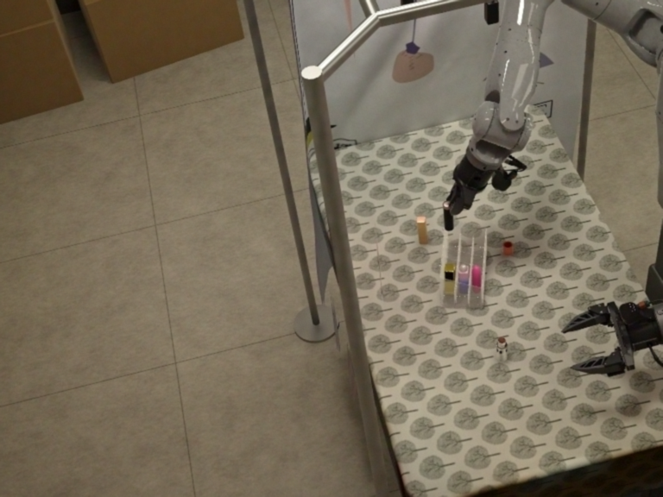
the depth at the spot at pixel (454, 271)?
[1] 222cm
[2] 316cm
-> [1] 222cm
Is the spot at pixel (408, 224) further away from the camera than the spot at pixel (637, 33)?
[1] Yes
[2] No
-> [1] Yes
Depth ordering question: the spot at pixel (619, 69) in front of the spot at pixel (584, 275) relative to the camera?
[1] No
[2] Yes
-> [1] No
